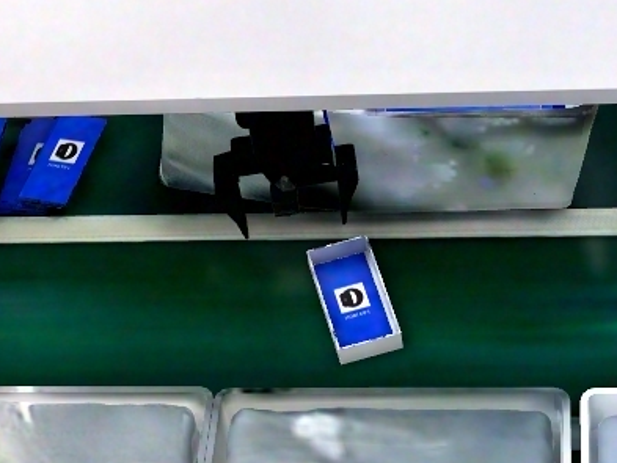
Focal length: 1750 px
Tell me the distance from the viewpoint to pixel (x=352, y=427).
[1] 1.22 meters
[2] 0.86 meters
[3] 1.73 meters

3

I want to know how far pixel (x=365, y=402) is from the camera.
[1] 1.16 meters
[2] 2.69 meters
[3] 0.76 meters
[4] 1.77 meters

4

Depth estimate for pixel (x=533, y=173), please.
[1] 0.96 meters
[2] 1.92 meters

2

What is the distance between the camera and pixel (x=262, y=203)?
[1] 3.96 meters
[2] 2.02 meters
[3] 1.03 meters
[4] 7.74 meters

2

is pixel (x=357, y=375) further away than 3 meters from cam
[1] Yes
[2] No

2

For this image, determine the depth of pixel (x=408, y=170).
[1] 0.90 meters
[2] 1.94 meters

2

